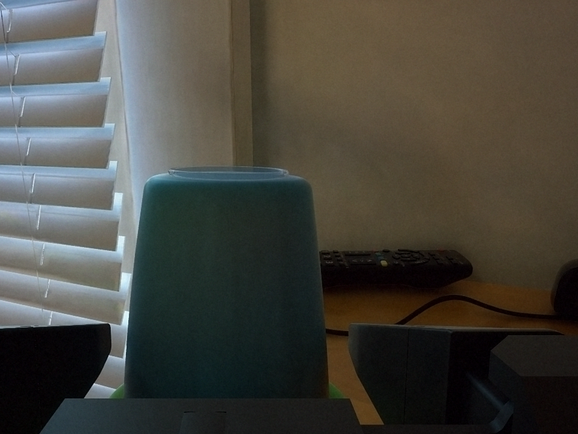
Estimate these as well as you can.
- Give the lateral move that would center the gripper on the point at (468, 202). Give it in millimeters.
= right 211
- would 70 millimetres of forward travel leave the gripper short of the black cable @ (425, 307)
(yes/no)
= yes
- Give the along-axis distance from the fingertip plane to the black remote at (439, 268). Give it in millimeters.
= 221
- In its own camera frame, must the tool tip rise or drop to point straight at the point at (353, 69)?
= up
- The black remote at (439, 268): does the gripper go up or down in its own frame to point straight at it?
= down
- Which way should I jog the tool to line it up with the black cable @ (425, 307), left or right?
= right
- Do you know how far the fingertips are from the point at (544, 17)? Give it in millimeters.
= 381
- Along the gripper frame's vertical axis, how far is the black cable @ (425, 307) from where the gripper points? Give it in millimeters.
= down 45
